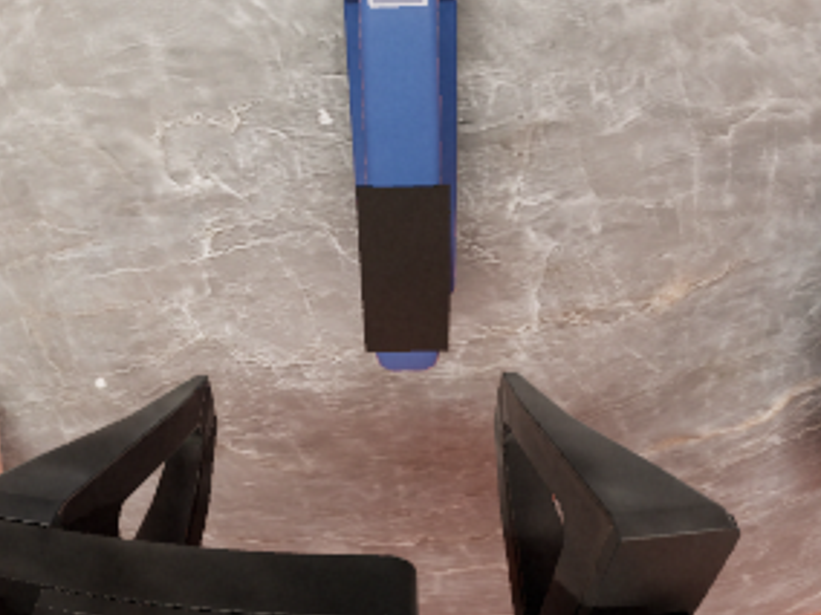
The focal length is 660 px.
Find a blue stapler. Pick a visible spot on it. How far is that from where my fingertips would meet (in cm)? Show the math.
Where the fingertips would meet: pixel (351, 398), depth ≈ 15.8 cm
Blue stapler: pixel (411, 319), depth ≈ 20.8 cm
Ahead = object depth - fingertip depth = 20.8 - 15.8 = 5.0 cm
Right of the fingertips ≈ 1.6 cm
Down from the fingertips ≈ -1.4 cm
Distance = √(ahead² + right² + down²) = √(5.0² + 1.6² + (-1.4)²) = 5.4 cm
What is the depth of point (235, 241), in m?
0.26
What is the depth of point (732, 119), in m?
0.23
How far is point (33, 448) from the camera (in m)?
0.34
